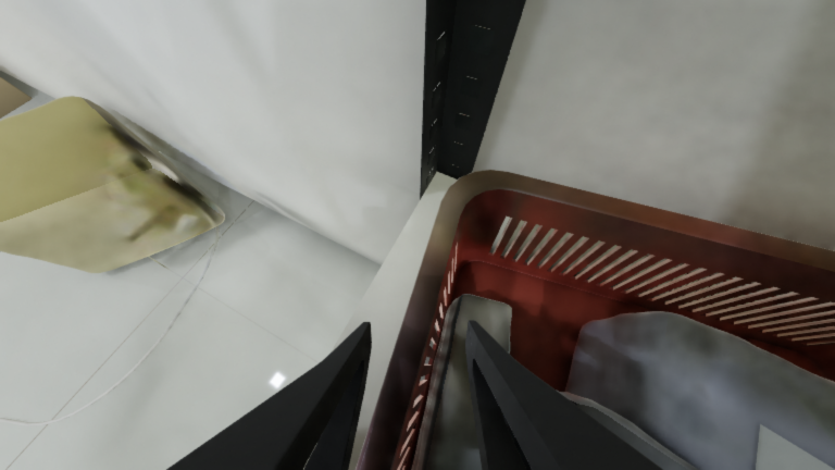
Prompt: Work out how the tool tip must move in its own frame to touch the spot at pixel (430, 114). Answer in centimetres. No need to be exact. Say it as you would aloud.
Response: Right one centimetre, up nine centimetres and forward twelve centimetres

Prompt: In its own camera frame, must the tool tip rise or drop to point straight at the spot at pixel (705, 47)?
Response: Up

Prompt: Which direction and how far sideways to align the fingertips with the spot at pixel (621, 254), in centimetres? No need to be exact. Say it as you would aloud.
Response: Right fourteen centimetres

